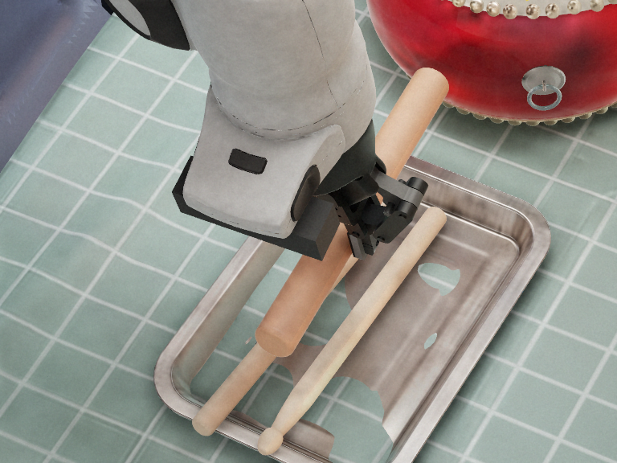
(1) How far from the camera would you say the point at (51, 216) is?
Solution: It's roughly 1.58 m from the lens.
(2) In the actual world, the point at (574, 243) is how far from the drumstick at (253, 373)?
Solution: Just about 0.25 m.
(3) Could you tell me how far apart the point at (51, 216) and the point at (584, 438) really are?
Solution: They're about 0.40 m apart.
(4) Quick one: depth of the drumstick at (253, 373)?
Solution: I'd estimate 1.46 m.
(5) The point at (251, 432) is less than 0.65 m from camera, true? Return a boolean.
Solution: False
(6) Estimate the distance between the camera and the point at (584, 438).
Solution: 1.45 m, roughly.
(7) What's the camera's distance to the point at (190, 78)?
Solution: It's 1.65 m away.
(8) Quick one: depth of the point at (92, 170)?
Solution: About 1.60 m.
